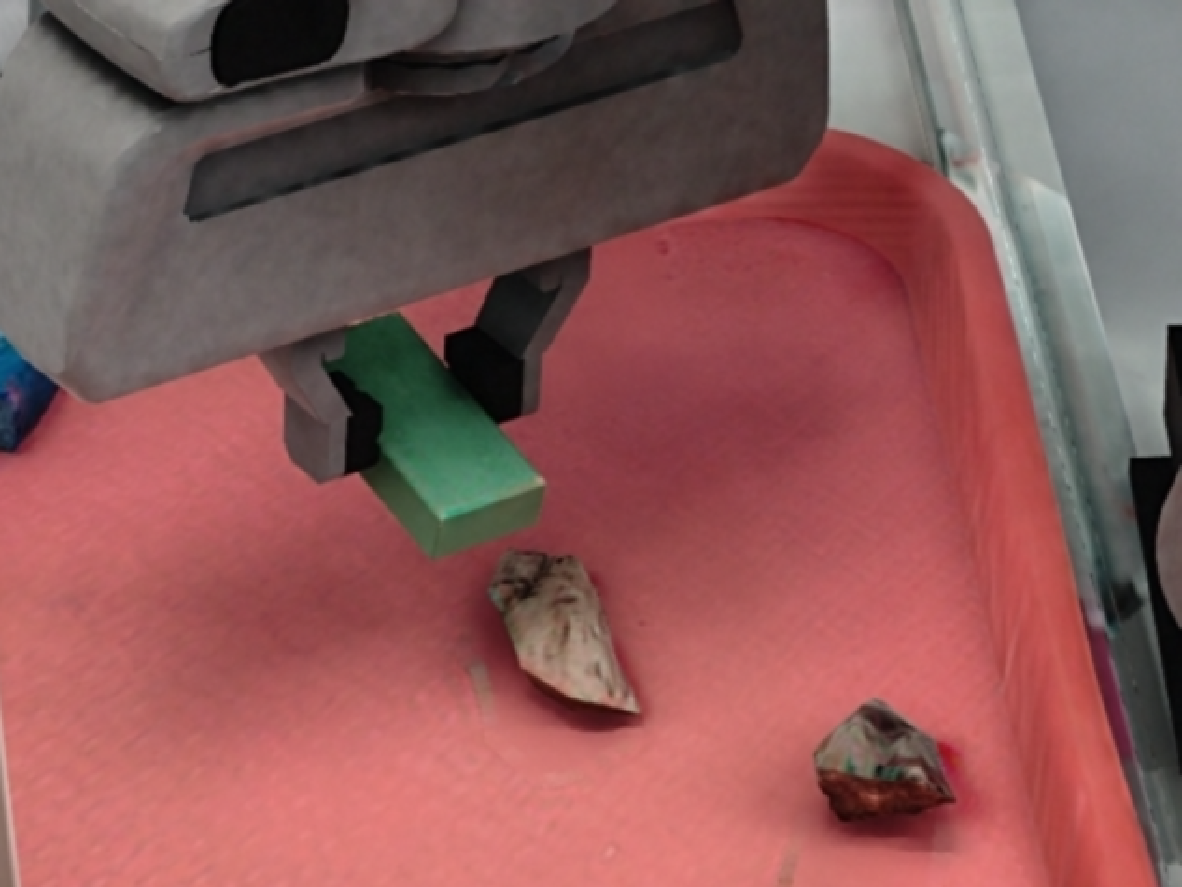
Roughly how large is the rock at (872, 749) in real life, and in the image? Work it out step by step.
Physical span ≈ 2.5 cm
Endpoints: (858, 708), (895, 815)
Apparent span = √((895 - 858)² + (815 - 708)²) = 113 px
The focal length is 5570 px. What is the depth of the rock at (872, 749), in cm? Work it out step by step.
Distance = focal length × physical span / apparent span = 5570 × 2.5 / 113 = 123.2 cm
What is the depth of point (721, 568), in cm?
128.9
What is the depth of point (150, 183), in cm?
113.2
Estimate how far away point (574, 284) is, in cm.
123.8
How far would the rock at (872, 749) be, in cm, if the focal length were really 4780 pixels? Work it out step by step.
Distance = focal length × physical span / apparent span = 4780 × 2.5 / 113 = 105.8 cm
